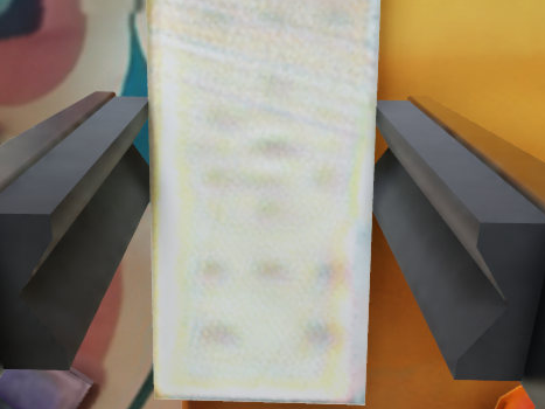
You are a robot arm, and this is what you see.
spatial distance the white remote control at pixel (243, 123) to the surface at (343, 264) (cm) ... 3
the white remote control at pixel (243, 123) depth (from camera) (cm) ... 11
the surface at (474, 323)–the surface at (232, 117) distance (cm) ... 6
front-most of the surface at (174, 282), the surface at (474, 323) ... surface at (474, 323)
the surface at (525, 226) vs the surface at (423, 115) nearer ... surface at (525, 226)
